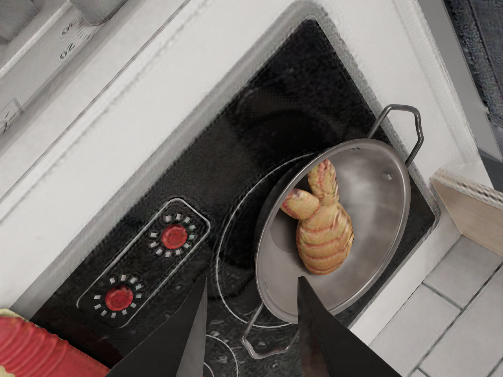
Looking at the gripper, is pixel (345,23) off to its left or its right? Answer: Right
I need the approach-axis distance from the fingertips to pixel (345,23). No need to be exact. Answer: 7 centimeters
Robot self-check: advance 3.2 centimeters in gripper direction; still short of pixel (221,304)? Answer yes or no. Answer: Yes
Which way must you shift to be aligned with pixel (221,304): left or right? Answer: Left
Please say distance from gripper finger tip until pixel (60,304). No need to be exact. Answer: 8 centimeters
